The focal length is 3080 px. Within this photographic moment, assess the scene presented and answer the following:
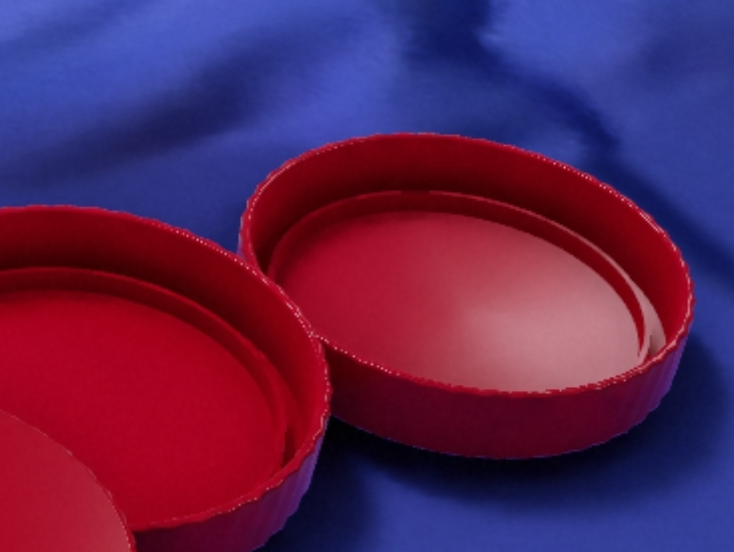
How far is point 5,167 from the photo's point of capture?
0.365 m

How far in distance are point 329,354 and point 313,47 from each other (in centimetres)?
7.4

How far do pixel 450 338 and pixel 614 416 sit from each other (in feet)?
0.078

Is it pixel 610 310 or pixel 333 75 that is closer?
pixel 610 310

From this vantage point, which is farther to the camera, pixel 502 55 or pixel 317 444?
pixel 502 55

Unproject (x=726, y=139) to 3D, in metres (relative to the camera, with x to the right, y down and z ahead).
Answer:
(0.047, -0.018, 0.404)

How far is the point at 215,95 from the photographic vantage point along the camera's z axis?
0.386 m

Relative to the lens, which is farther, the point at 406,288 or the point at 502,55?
the point at 502,55

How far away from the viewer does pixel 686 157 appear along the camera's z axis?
1.309ft

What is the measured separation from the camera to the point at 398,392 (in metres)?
0.333

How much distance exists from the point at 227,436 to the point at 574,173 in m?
0.065

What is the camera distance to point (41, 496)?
290mm

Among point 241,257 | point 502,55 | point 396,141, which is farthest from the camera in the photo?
point 502,55

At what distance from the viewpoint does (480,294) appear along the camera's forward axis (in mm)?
362

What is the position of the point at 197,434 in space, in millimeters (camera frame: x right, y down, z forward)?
(-18, 17, 330)

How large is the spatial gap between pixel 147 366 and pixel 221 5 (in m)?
0.080

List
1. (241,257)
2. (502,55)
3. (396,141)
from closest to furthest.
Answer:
(241,257)
(396,141)
(502,55)

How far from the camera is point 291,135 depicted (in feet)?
1.256

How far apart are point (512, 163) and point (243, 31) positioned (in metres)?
0.045

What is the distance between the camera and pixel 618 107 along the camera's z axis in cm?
40.4

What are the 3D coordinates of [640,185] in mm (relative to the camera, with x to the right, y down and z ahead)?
(35, -11, 392)

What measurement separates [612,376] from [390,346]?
0.026m

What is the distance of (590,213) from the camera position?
372mm
